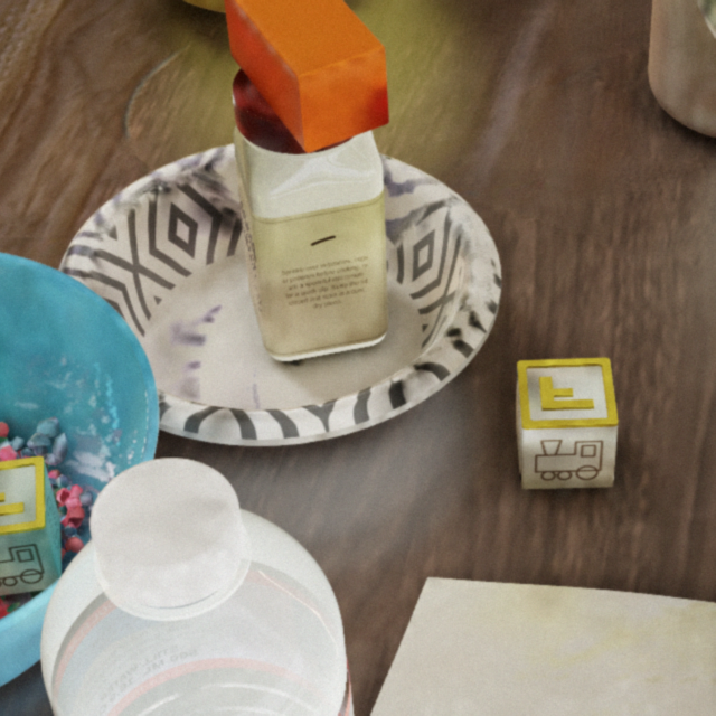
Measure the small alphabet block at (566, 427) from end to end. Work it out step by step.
Physical span ≈ 4.2 cm
Edge pixels: (565, 359), (568, 487)
Apparent span = √((568 - 565)² + (487 - 359)²) = 128 px
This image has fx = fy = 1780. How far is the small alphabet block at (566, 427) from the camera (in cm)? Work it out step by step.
Depth = focal length · physical span / apparent span = 1780 · 4.2 / 128 = 58.4 cm
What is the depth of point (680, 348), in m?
0.61
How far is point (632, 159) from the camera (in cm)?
68.7
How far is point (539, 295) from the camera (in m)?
0.64
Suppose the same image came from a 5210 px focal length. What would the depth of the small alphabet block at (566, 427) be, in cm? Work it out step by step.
Depth = focal length · physical span / apparent span = 5210 · 4.2 / 128 = 171.0 cm
